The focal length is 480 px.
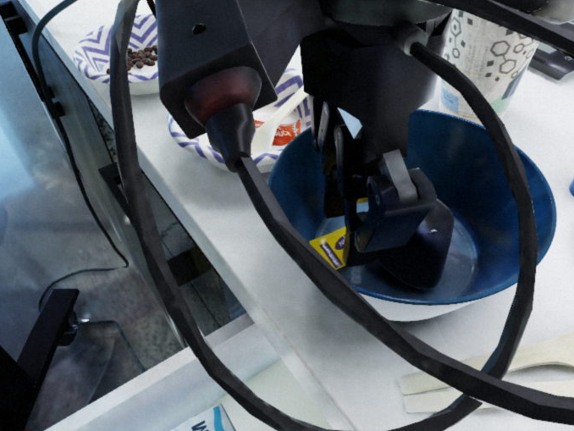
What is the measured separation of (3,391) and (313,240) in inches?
36.27

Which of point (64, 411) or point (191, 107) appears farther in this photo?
point (64, 411)

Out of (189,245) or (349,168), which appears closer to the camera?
(349,168)

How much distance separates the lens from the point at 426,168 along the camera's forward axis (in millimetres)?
374

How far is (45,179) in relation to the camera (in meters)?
1.756

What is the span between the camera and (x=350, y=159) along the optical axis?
26.1cm

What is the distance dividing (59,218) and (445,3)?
1.671 meters

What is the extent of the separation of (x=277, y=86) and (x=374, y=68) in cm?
27.3

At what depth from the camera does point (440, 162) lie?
367 millimetres

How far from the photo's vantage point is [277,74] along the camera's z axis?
0.551 feet

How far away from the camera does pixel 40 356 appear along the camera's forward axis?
1.102 m

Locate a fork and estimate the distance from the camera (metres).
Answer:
[566, 350], 0.290 metres

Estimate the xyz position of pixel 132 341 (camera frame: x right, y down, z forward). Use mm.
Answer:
(-413, 337, 1280)

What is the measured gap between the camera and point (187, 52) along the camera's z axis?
157 mm

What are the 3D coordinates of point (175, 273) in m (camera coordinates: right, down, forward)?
(-0.114, 0.060, 0.492)

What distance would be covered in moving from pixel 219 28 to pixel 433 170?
252 mm

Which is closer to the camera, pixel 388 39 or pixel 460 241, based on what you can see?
pixel 388 39

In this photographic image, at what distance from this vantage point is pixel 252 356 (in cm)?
42.4
